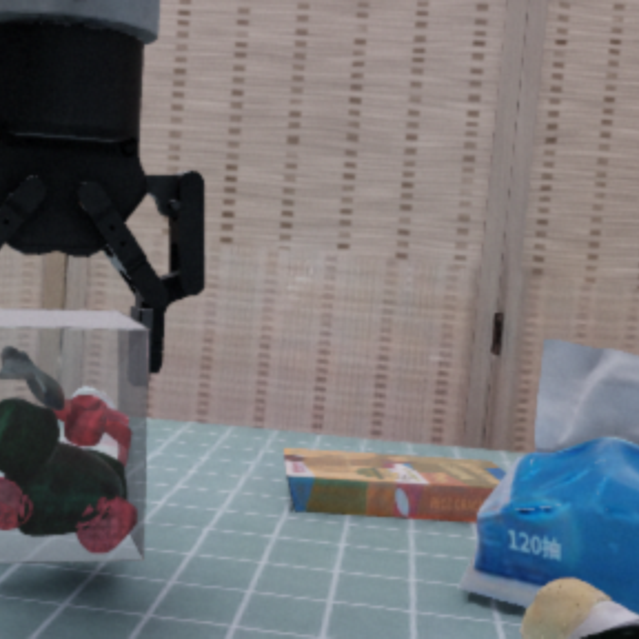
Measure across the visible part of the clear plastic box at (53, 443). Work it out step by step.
Actual span ≈ 12.1 cm
Edges: (53, 308), (53, 563)
Span in pixels = 563 - 308 = 255 px
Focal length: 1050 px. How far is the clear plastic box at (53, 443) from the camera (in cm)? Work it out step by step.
Depth = focal length × actual span / span in pixels = 1050 × 12.1 / 255 = 49.8 cm
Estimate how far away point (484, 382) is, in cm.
121.9
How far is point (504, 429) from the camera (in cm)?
123.0
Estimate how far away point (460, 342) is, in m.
1.220
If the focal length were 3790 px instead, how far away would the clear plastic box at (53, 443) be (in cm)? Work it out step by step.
Depth = focal length × actual span / span in pixels = 3790 × 12.1 / 255 = 179.8 cm
